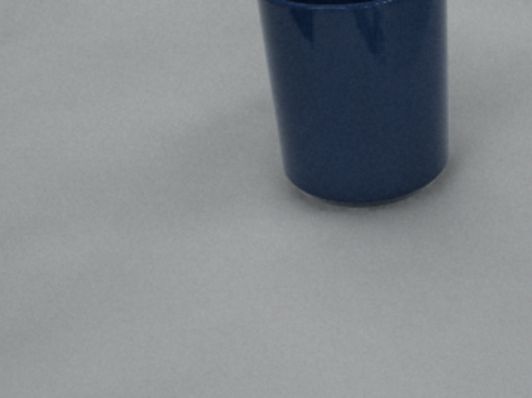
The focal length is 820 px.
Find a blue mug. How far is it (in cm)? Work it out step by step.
Position in the image: (352, 54)
Edge pixels: (269, 77), (448, 73)
Size in pixels = √((448 − 269)² + (77 − 73)²) = 179 px
True size ≈ 7.6 cm
Distance from the camera = focal length × true size ÷ size in pixels = 820 × 7.6 ÷ 179 = 34.8 cm
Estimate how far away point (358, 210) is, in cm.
36.1
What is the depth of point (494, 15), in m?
0.53
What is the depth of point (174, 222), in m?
0.37
